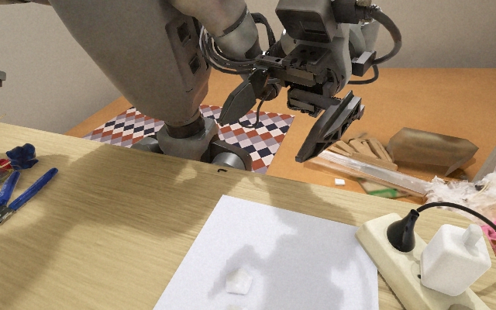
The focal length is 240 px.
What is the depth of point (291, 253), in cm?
29.6
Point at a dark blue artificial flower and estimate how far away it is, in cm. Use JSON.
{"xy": [25, 156], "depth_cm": 47.5}
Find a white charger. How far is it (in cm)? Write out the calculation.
Pixel: (444, 262)
Edges: (455, 226), (455, 295)
Apparent span = 295 - 226 = 69 px
Real span ~ 6.3 cm
Distance = focal length * real span / apparent span = 240 * 6.3 / 69 = 21.9 cm
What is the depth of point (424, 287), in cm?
22.8
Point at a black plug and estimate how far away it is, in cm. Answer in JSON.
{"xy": [406, 234], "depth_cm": 25.1}
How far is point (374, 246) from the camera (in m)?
0.274
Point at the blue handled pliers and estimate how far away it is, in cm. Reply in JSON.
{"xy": [18, 202], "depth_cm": 39.4}
